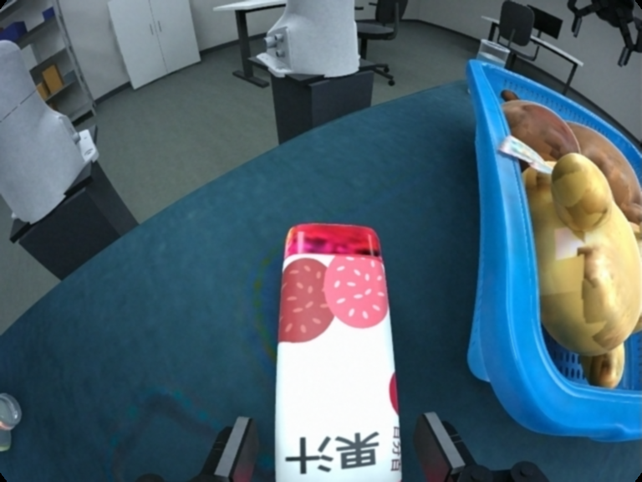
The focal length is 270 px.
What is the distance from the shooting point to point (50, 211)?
0.229 meters

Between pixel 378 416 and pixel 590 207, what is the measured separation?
127 millimetres

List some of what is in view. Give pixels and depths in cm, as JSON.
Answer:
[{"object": "red white juice bottle", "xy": [313, 438], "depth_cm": 8.6}]

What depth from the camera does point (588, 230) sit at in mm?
84

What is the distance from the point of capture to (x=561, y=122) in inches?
5.94

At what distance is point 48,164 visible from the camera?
0.693 ft

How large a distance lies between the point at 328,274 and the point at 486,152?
10.2 cm

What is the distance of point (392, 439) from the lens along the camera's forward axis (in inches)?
3.46

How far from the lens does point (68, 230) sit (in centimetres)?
26.4

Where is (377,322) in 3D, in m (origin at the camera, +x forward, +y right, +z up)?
(0.117, 0.025, -0.036)

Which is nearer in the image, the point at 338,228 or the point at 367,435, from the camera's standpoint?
the point at 367,435

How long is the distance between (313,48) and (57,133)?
0.393 m

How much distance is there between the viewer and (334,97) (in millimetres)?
421

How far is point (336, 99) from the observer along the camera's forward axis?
0.428 metres

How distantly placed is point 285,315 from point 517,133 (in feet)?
0.722

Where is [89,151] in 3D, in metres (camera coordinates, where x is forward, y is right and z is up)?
(0.289, -0.349, 0.134)

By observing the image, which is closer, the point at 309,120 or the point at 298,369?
the point at 298,369
